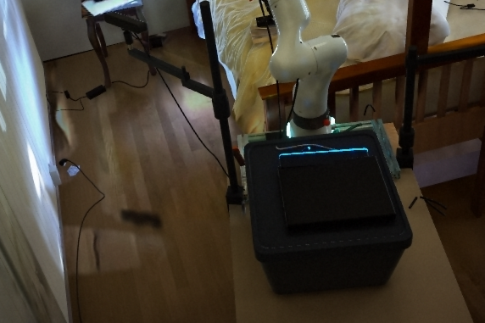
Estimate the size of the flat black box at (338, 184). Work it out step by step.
Actual size ~ 27.3 cm
Opposite edges: (281, 190), (384, 180)
Apparent size = sqrt((384 - 281)**2 + (190 - 180)**2) = 103 px
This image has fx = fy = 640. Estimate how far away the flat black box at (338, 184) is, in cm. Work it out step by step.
Distance from the camera = focal length * actual size / apparent size = 640 * 27.3 / 103 = 169.6 cm
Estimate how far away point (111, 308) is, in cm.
279.4
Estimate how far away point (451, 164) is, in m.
2.96
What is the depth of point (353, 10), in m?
2.58
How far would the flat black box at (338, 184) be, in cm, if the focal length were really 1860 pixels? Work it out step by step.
Distance from the camera = focal length * actual size / apparent size = 1860 * 27.3 / 103 = 493.0 cm
